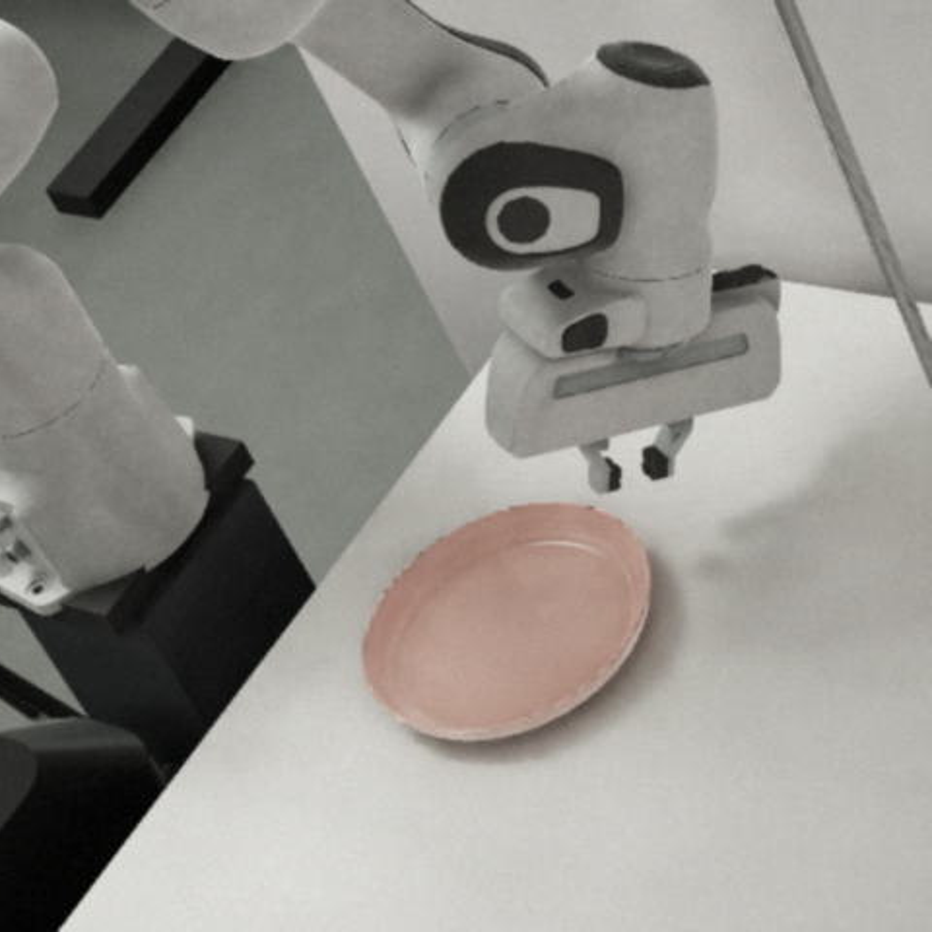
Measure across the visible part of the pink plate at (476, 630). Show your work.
True span ~ 20.0 cm
Edges: (370, 691), (646, 552)
Apparent span = sqrt((646 - 370)**2 + (691 - 552)**2) = 309 px
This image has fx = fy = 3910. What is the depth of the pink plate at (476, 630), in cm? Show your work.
Distance from the camera = focal length * true span / apparent span = 3910 * 20.0 / 309 = 253.1 cm
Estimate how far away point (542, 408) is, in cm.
243.7
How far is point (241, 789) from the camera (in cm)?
254.8
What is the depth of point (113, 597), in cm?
270.7
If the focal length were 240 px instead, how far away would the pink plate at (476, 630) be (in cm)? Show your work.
Distance from the camera = focal length * true span / apparent span = 240 * 20.0 / 309 = 15.5 cm
